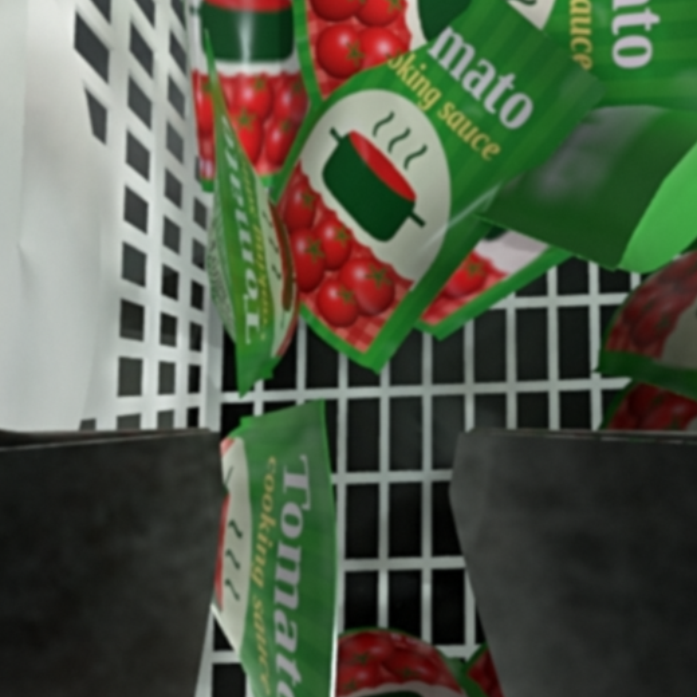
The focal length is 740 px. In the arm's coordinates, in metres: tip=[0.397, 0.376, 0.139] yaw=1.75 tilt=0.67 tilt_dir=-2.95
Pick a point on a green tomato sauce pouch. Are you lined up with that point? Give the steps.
Green tomato sauce pouch: pixel (267, 312)
Going straight down, the gripper lands at: (319, 412)
Gap right in the image: about -0.017 m
Gap up in the image: about 0.034 m
Image right, in the arm's axes = (cos(yaw), sin(yaw)) = (cos(1.75), sin(1.75)) = (-0.178, 0.984)
Image up, in the arm's axes = (-sin(yaw), cos(yaw)) = (-0.984, -0.178)
Move = gap right * image right + gap up * image up = -0.017 * (-0.178, 0.984) + 0.034 * (-0.984, -0.178) = (-0.030, -0.023) m
Goal = tip + move = (0.397, 0.376) + (-0.030, -0.023) = (0.367, 0.353) m
Distance to move = sqrt((-0.030)^2 + (-0.023)^2) = 0.038 m
Lined up (within 0.02 m)? 0.038 >= 0.02, so no
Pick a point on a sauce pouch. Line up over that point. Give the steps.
Sauce pouch: pixel (476, 118)
Going straight down, the gripper lands at: (319, 412)
Gap right in the image: about 0.064 m
Gap up in the image: about 0.110 m
Image right, in the arm's axes = (cos(yaw), sin(yaw)) = (cos(1.75), sin(1.75)) = (-0.178, 0.984)
Image up, in the arm's axes = (-sin(yaw), cos(yaw)) = (-0.984, -0.178)
Move = gap right * image right + gap up * image up = 0.064 * (-0.178, 0.984) + 0.110 * (-0.984, -0.178) = (-0.120, 0.043) m
Goal = tip + move = (0.397, 0.376) + (-0.120, 0.043) = (0.277, 0.419) m
Distance to move = sqrt((-0.120)^2 + 0.043^2) = 0.127 m
Already lined up (within 0.02 m)? 0.127 >= 0.02, so no
